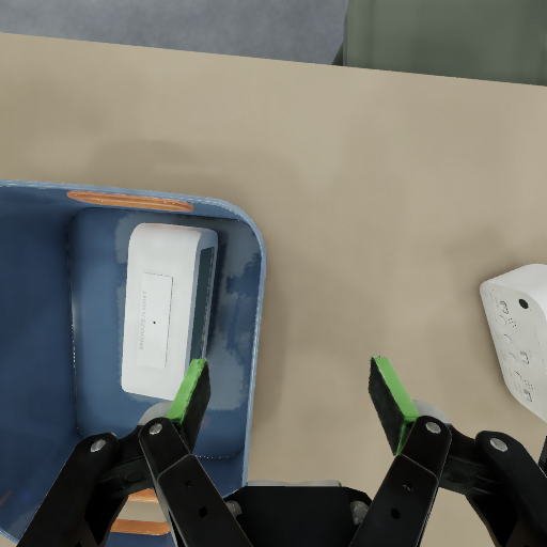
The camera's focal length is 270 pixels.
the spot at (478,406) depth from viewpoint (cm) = 28.9
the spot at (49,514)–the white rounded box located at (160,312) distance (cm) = 12.2
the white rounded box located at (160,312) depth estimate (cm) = 18.9
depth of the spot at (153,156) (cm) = 24.9
